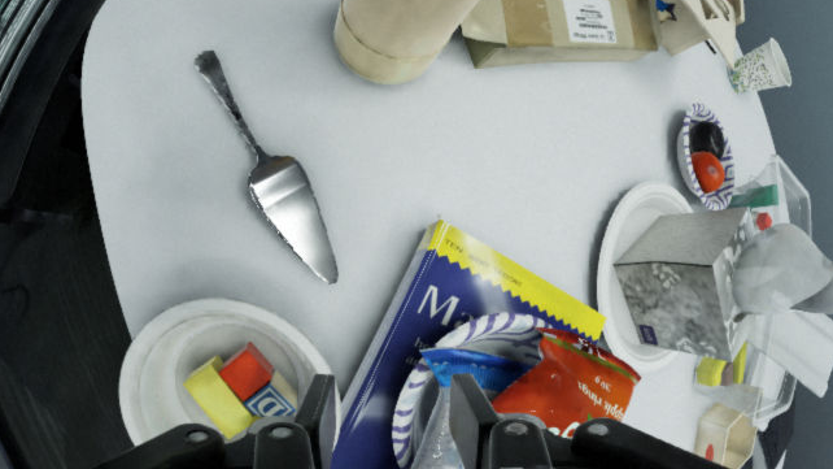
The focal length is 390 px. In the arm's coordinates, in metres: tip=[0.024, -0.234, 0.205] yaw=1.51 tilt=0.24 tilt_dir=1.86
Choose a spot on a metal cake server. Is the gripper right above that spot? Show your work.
Metal cake server: pixel (288, 185)
Going straight down, the gripper lands at: (333, 313)
Gap right in the picture ≈ -0.037 m
Gap up in the picture ≈ 0.100 m
Picture right, in the arm's axes = (cos(yaw), sin(yaw)) = (cos(1.51), sin(1.51)) = (0.061, 0.998)
Picture up, in the arm's axes = (-sin(yaw), cos(yaw)) = (-0.998, 0.061)
Move = gap right × picture right + gap up × picture up = -0.037 × (0.061, 0.998) + 0.100 × (-0.998, 0.061) = (-0.102, -0.031) m
New position = tip + move = (0.024, -0.234) + (-0.102, -0.031) = (-0.078, -0.265) m
Length of the move = √((-0.102)² + (-0.031)²) = 0.107 m
Lined up (within 0.02 m)? 0.107 ≥ 0.02, so no
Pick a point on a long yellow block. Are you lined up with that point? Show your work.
Long yellow block: pixel (226, 416)
Going straight down, the gripper lands at: (333, 313)
Gap right in the picture ≈ -0.086 m
Gap up in the picture ≈ -0.074 m
Picture right, in the arm's axes = (cos(yaw), sin(yaw)) = (cos(1.51), sin(1.51)) = (0.061, 0.998)
Picture up, in the arm's axes = (-sin(yaw), cos(yaw)) = (-0.998, 0.061)
Move = gap right × picture right + gap up × picture up = -0.086 × (0.061, 0.998) + (-0.074) × (-0.998, 0.061) = (0.069, -0.090) m
New position = tip + move = (0.024, -0.234) + (0.069, -0.090) = (0.093, -0.324) m
Length of the move = √(0.069² + (-0.090)²) = 0.113 m
Lined up (within 0.02 m)? 0.113 ≥ 0.02, so no
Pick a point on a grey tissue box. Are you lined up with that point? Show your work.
Grey tissue box: pixel (687, 253)
Going straight down, the gripper lands at: (333, 313)
Gap right in the picture ≈ 0.308 m
Gap up in the picture ≈ 0.044 m
Picture right, in the arm's axes = (cos(yaw), sin(yaw)) = (cos(1.51), sin(1.51)) = (0.061, 0.998)
Picture up, in the arm's axes = (-sin(yaw), cos(yaw)) = (-0.998, 0.061)
Move = gap right × picture right + gap up × picture up = 0.308 × (0.061, 0.998) + 0.044 × (-0.998, 0.061) = (-0.025, 0.310) m
New position = tip + move = (0.024, -0.234) + (-0.025, 0.310) = (-0.001, 0.076) m
Length of the move = √((-0.025)² + 0.310²) = 0.311 m
Lined up (within 0.02 m)? 0.311 ≥ 0.02, so no
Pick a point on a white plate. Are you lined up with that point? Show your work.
White plate: pixel (624, 231)
Going straight down, the gripper lands at: (333, 313)
Gap right in the picture ≈ 0.317 m
Gap up in the picture ≈ 0.069 m
Picture right, in the arm's axes = (cos(yaw), sin(yaw)) = (cos(1.51), sin(1.51)) = (0.061, 0.998)
Picture up, in the arm's axes = (-sin(yaw), cos(yaw)) = (-0.998, 0.061)
Move = gap right × picture right + gap up × picture up = 0.317 × (0.061, 0.998) + 0.069 × (-0.998, 0.061) = (-0.050, 0.321) m
New position = tip + move = (0.024, -0.234) + (-0.050, 0.321) = (-0.026, 0.087) m
Length of the move = √((-0.050)² + 0.321²) = 0.325 m
Lined up (within 0.02 m)? 0.325 ≥ 0.02, so no
